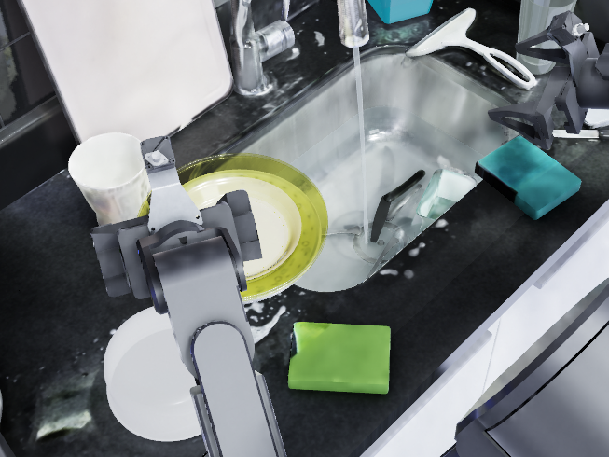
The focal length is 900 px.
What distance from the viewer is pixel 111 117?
1177mm

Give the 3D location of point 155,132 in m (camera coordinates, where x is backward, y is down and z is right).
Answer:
(-1.241, -0.130, -0.204)

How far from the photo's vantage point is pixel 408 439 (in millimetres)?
1185

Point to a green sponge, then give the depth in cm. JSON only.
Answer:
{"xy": [314, 356], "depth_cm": 100.6}

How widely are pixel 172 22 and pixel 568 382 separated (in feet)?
2.809

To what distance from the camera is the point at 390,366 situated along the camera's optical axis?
40.04 inches

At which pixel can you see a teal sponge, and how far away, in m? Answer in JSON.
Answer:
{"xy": [503, 166], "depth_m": 1.186}

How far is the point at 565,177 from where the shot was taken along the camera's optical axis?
3.836 feet

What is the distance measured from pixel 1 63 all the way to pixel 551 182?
69.8 cm

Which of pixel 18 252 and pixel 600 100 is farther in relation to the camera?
pixel 18 252

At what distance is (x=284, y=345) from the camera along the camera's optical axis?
1.040m

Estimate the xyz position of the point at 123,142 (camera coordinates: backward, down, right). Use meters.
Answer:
(-1.113, -0.105, -0.221)

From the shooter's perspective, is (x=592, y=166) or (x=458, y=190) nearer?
(x=592, y=166)

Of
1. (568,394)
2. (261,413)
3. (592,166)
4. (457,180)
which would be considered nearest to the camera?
(568,394)

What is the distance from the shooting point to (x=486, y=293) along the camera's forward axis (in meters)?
1.078

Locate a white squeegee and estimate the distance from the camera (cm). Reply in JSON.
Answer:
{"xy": [457, 34], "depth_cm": 137.1}

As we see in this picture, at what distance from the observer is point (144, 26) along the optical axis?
1.156 m

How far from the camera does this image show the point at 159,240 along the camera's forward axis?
75.2 centimetres

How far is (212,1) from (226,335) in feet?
2.146

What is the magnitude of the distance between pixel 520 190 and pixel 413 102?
1.103ft
